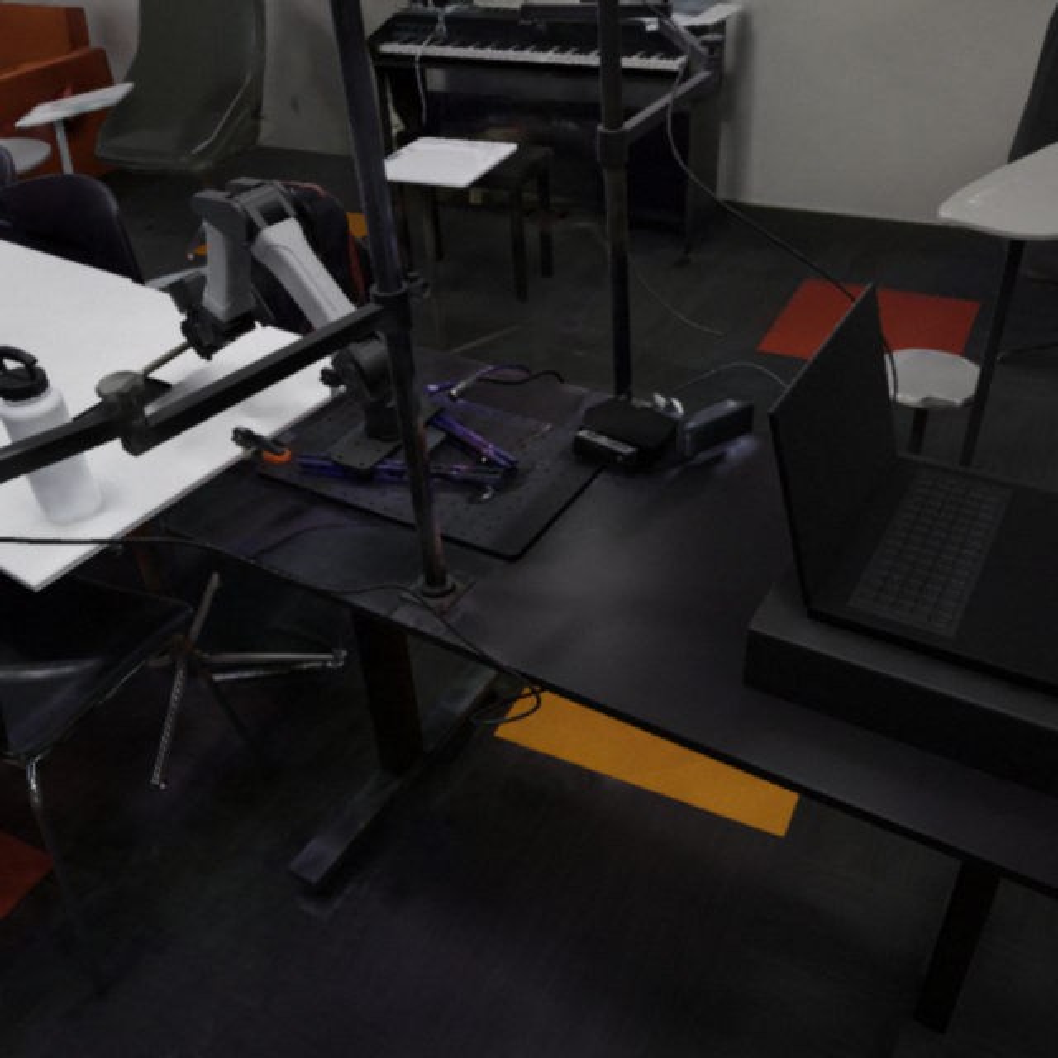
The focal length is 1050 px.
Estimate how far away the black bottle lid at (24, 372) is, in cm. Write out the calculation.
Real size ≈ 7.1 cm
Edges: (24, 350), (24, 399)
Size in the image = 399 − 350 = 49 px
Distance from the camera = focal length × real size / size in the image = 1050 × 7.1 / 49 = 152.1 cm
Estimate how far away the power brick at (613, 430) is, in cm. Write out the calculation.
Real size ≈ 13.2 cm
Edges: (582, 417), (666, 453)
Size in the image = √((666 − 582)² + (453 − 417)²) = 91 px
Distance from the camera = focal length × real size / size in the image = 1050 × 13.2 / 91 = 152.3 cm
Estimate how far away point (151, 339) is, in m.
2.129
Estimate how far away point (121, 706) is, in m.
2.320
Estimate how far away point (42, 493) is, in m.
1.600
